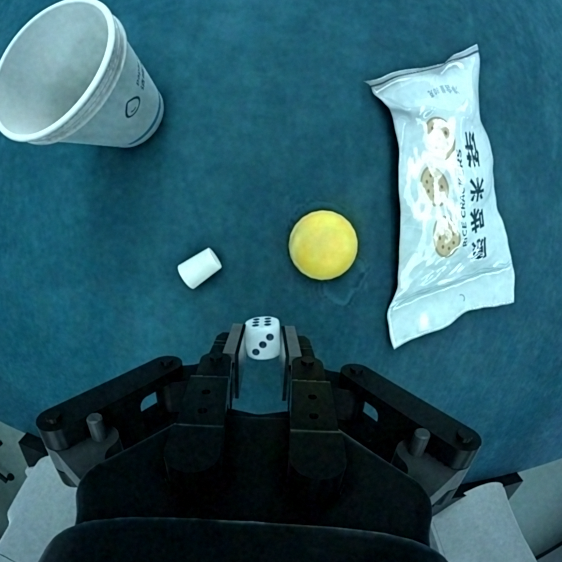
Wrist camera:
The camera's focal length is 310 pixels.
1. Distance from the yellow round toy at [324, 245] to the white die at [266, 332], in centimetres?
About 7.3 centimetres.
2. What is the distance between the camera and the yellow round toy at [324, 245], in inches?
About 7.5 inches.
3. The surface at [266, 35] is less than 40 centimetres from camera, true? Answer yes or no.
Yes.
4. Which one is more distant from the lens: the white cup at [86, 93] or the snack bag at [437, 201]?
The snack bag.
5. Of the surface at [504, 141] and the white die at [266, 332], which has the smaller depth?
The white die at [266, 332].
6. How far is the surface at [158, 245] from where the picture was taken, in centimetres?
About 20.5 centimetres.
